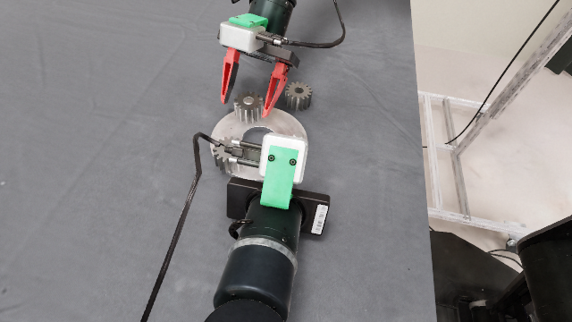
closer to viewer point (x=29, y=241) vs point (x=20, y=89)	Point (x=29, y=241)
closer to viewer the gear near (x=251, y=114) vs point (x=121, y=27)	The gear near (x=251, y=114)
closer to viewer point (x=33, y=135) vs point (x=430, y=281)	Point (x=430, y=281)
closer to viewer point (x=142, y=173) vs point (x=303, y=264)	Point (x=303, y=264)
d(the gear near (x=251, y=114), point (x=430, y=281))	304 millimeters
